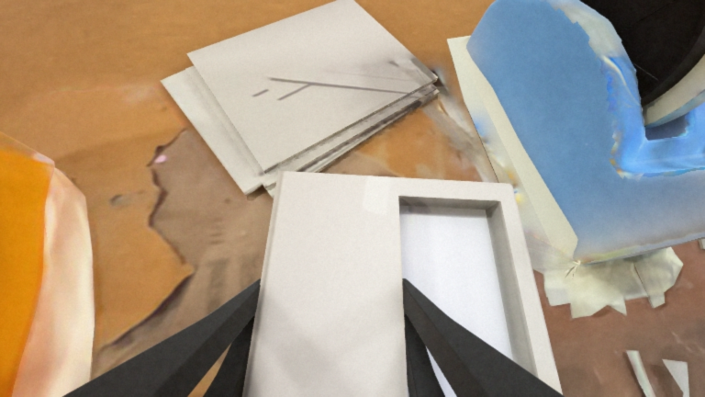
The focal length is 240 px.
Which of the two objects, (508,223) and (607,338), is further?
(607,338)

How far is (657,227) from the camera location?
111 millimetres

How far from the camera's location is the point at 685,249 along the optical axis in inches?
6.30

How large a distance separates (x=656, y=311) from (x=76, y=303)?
1.054 feet

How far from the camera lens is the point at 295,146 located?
0.513 ft

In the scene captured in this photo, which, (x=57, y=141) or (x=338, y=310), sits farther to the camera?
(x=57, y=141)

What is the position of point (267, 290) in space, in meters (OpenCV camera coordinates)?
(-0.034, 0.037, 0.098)

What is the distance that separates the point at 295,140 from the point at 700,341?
0.267 m

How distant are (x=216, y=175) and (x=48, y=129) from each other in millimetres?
121

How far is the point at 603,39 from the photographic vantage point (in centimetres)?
12.3

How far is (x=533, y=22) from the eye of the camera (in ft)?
0.502

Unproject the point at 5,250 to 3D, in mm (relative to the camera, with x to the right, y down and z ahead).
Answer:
(-157, 23, 109)

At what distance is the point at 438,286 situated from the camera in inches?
4.55

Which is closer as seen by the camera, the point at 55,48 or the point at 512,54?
the point at 512,54

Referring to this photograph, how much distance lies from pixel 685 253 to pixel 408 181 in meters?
0.200

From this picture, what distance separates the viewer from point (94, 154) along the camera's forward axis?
6.21 inches

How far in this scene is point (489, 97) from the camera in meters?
0.189
